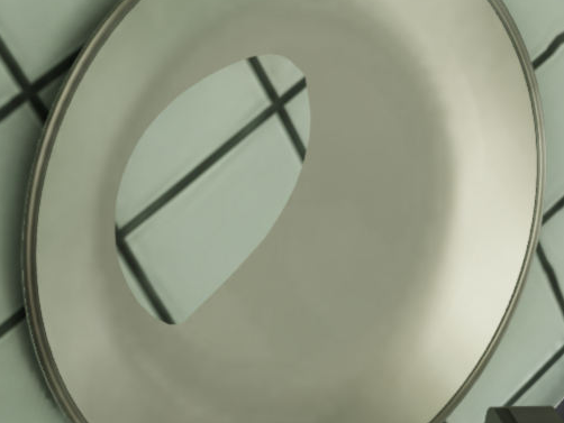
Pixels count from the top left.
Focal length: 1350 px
Operator: How far are pixel <438, 313> and the plate @ <449, 154> from each other? Round it.
Robot: 4 cm.
Operator: Depth estimate for the plate @ <449, 154>, please.
A: 13 cm
B: 20 cm
C: 32 cm
D: 8 cm
Robot: C
Operator: Q: distance between pixel <115, 111> and pixel <225, 282>?
A: 9 cm
B: 16 cm
C: 5 cm
Robot: C
Operator: Along the viewing direction, how far away is pixel <242, 236>?
A: 137 cm
B: 294 cm
C: 63 cm
D: 29 cm
Robot: D
Operator: Could you tell me how far apart pixel <242, 236> and pixel <161, 146> really are? Round it.
Robot: 3 cm.
Operator: How do pixel <115, 111> and pixel <438, 313> compare, which is closer to the camera?
A: pixel <438, 313>
B: pixel <115, 111>
Robot: B
